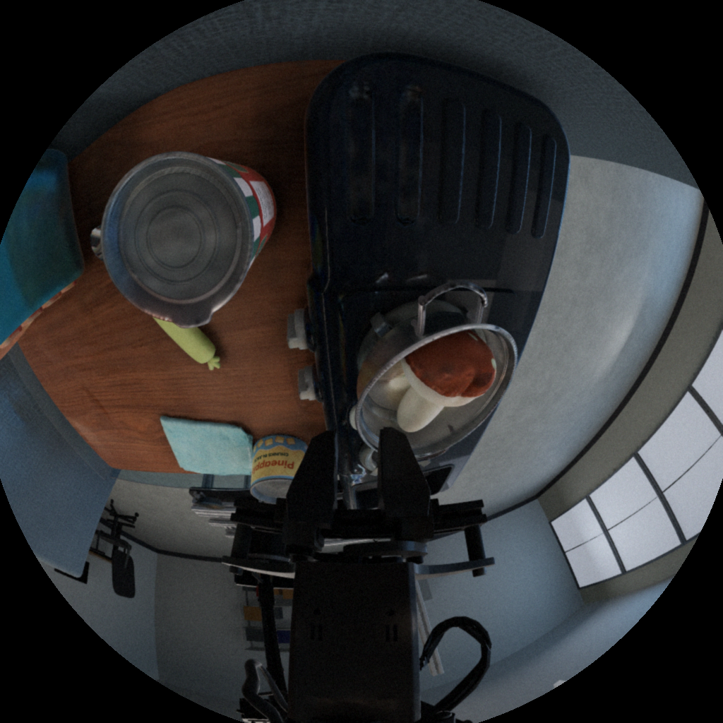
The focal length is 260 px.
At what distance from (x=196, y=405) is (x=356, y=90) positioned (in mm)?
274

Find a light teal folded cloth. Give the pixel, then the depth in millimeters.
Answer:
(229, 443), 252 millimeters

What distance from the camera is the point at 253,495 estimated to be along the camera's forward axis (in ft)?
0.78

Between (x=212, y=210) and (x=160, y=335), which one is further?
(x=160, y=335)

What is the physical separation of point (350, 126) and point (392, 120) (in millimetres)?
20

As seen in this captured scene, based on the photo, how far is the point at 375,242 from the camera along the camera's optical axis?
12.1cm

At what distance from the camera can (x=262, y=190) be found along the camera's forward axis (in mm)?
98

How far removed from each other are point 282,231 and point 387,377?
0.374ft

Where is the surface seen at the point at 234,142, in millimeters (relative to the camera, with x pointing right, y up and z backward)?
(-75, 129, -104)

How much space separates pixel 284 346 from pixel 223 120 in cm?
17.1

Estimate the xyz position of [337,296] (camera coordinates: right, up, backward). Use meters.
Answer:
(-0.013, 0.035, -0.136)

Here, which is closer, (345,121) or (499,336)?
(345,121)

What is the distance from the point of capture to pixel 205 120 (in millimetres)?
88

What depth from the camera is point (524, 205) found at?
0.378 feet

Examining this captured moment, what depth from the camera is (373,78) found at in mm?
67

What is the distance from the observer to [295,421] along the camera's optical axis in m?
0.26

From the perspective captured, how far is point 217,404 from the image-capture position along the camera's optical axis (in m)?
0.23

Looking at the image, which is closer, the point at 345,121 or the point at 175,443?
the point at 345,121
